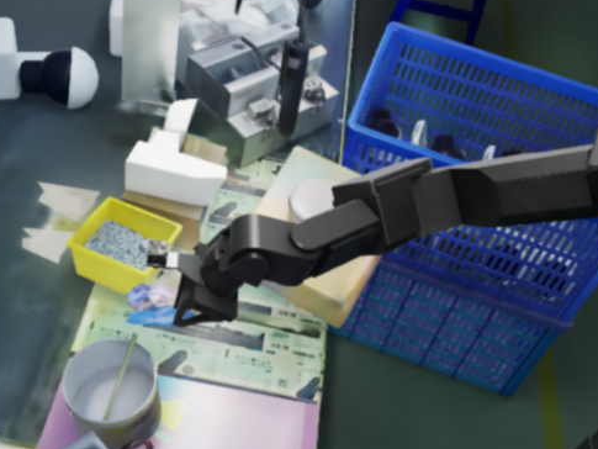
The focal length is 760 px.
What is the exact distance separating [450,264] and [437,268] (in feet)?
0.115

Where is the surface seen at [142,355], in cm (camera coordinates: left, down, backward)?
(22.6, 19.0, -109.4)

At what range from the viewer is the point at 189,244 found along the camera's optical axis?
1326mm

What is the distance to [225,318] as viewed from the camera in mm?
984

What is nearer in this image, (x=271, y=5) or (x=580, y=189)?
(x=580, y=189)

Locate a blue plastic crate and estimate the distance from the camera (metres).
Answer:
(589,94), 2.004 metres

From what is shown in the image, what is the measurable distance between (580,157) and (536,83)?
1.165m

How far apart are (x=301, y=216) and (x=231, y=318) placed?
340 millimetres

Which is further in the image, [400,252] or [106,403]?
[400,252]

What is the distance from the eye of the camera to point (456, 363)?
88.43 inches

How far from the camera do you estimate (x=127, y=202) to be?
1284 millimetres

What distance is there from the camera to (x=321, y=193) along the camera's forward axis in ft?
4.341

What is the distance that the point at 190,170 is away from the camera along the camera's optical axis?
1.253 meters

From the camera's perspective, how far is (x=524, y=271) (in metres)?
1.870

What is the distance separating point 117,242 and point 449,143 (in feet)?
3.845

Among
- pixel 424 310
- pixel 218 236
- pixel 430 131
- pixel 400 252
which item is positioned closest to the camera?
pixel 218 236

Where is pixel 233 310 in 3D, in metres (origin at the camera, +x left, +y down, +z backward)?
(0.085, 0.111, -0.989)

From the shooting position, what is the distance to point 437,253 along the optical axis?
190.6 centimetres
